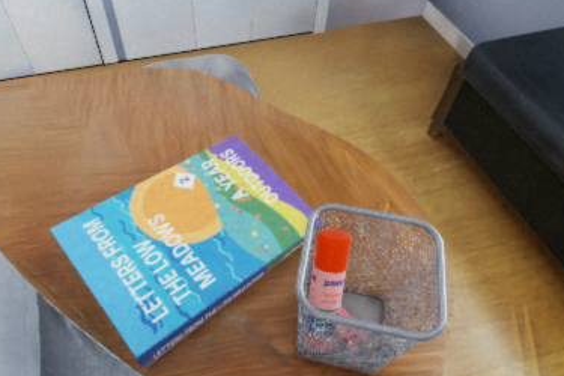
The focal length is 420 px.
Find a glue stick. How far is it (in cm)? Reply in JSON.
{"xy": [321, 288], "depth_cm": 35.3}
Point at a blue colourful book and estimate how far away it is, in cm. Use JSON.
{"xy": [206, 245], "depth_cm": 41.6}
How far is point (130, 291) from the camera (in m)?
0.380
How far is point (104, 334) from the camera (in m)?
0.409
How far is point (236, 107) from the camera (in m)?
0.604
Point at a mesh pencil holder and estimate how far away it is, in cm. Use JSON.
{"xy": [370, 361], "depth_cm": 35.1}
